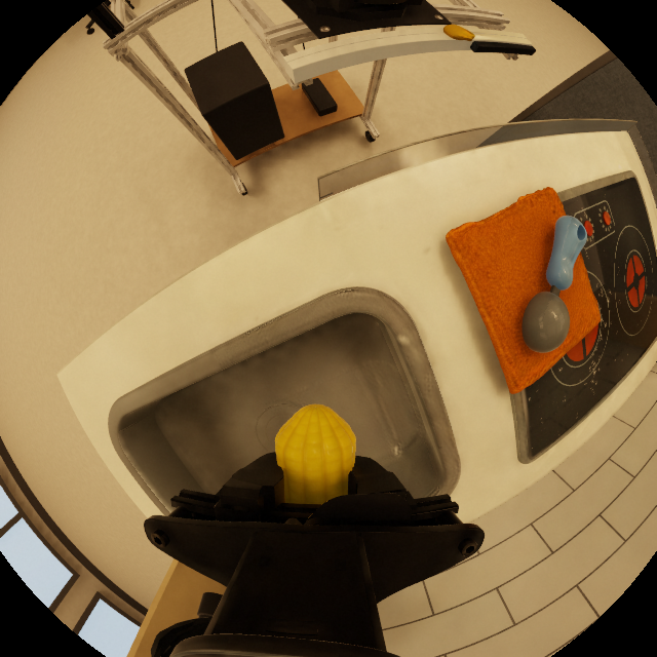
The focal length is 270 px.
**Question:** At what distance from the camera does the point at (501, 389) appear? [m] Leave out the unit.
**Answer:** 0.154

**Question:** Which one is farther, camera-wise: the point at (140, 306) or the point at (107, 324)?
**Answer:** point at (107, 324)

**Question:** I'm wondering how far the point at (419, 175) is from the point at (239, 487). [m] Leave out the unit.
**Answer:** 0.171

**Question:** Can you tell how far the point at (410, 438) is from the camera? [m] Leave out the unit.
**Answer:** 0.226

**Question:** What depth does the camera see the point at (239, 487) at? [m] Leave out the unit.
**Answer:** 0.075

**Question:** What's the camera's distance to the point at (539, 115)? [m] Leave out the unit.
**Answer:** 0.304

